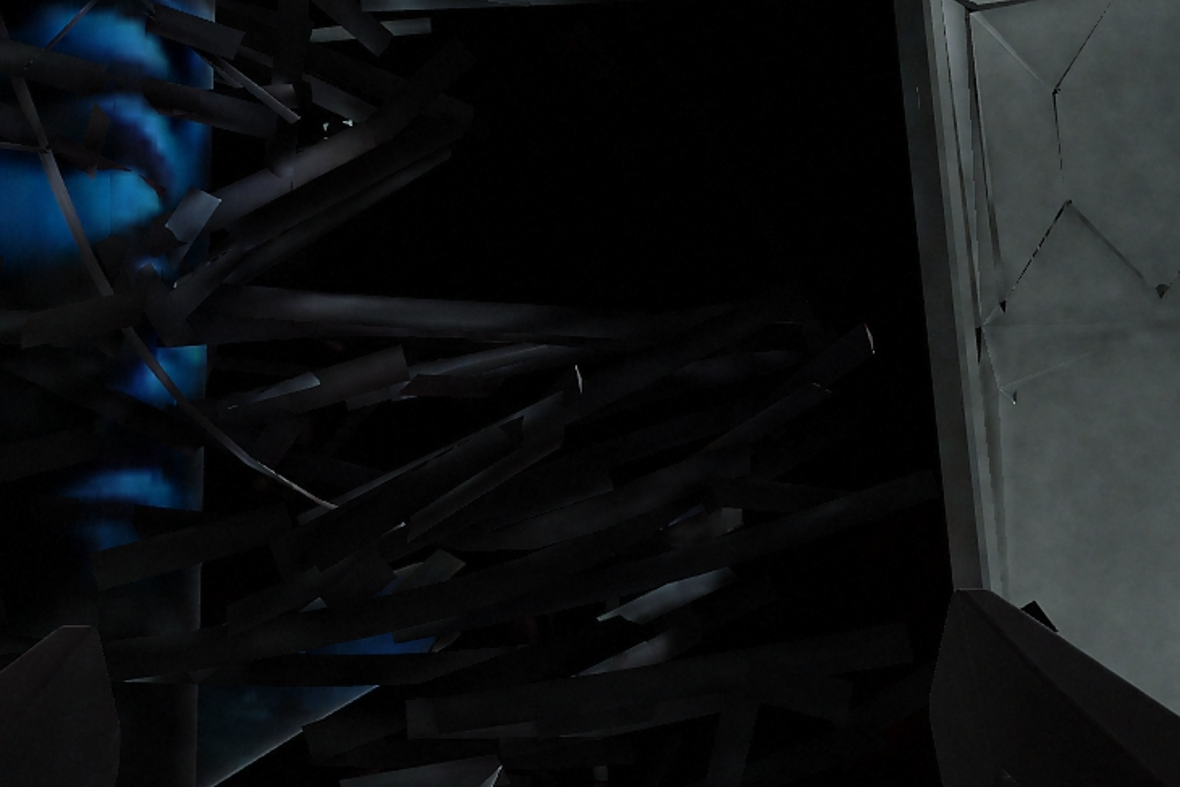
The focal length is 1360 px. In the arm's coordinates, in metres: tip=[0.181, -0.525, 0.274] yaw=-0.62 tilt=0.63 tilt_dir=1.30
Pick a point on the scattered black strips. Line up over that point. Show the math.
Scattered black strips: at (542, 724)
Spot straight below the gripper: (735, 498)
Gap right in the image ≈ -0.038 m
Gap up in the image ≈ -0.046 m
Image right, in the arm's axes = (cos(yaw), sin(yaw)) = (cos(-0.62), sin(-0.62)) = (0.814, -0.581)
Image up, in the arm's axes = (-sin(yaw), cos(yaw)) = (0.581, 0.814)
Move = gap right × image right + gap up × image up = -0.038 × (0.814, -0.581) + (-0.046) × (0.581, 0.814) = (-0.058, -0.015) m
New position = tip + move = (0.181, -0.525) + (-0.058, -0.015) = (0.123, -0.540) m
Length of the move = √((-0.058)² + (-0.015)²) = 0.060 m
Lined up before the move (within 0.02 m)? 0.060 ≥ 0.02, so no
